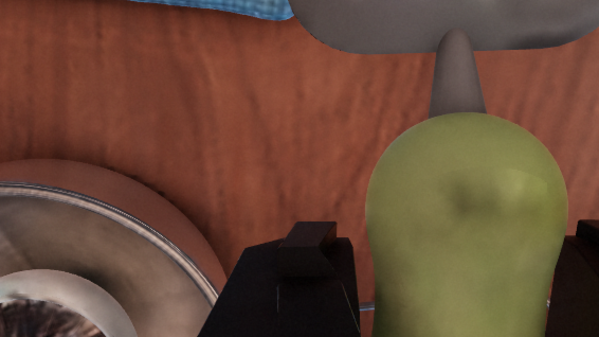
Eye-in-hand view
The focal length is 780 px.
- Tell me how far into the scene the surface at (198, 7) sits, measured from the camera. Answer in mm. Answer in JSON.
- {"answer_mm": 173}
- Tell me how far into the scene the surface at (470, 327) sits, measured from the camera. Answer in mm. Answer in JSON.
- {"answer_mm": 70}
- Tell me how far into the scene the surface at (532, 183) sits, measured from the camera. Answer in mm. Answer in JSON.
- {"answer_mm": 66}
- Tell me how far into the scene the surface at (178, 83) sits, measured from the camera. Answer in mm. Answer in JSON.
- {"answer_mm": 180}
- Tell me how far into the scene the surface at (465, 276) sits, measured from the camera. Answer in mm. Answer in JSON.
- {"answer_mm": 67}
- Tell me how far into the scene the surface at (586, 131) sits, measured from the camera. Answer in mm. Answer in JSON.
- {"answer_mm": 184}
